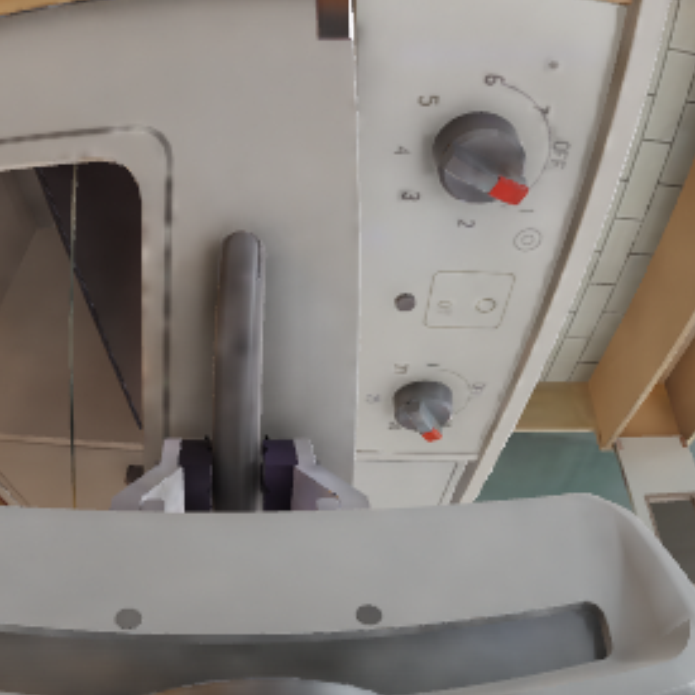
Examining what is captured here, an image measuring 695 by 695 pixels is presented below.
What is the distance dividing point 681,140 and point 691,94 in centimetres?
5.2

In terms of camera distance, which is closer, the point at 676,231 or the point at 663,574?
the point at 663,574

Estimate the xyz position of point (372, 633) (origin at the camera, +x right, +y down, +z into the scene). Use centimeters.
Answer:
(0.7, 5.3, 10.4)

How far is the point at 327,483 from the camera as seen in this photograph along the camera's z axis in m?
0.159

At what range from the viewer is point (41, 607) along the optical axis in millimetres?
95

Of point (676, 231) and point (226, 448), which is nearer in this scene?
point (226, 448)

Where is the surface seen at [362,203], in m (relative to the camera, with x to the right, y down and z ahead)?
(0.008, -0.065, 0.269)

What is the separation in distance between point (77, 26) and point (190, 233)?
0.316 ft

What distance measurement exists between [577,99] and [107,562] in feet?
0.778

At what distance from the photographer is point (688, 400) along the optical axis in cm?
77.8

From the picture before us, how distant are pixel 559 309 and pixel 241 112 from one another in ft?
0.654

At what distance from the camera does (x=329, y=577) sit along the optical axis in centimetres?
11.5

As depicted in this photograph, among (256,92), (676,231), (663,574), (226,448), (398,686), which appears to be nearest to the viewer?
(398,686)

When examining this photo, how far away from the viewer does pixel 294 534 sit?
126mm

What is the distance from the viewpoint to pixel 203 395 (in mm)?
197

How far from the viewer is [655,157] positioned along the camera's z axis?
21.66 inches

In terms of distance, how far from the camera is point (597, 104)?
0.748 feet

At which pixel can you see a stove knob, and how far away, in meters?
[468,142], 0.228 meters
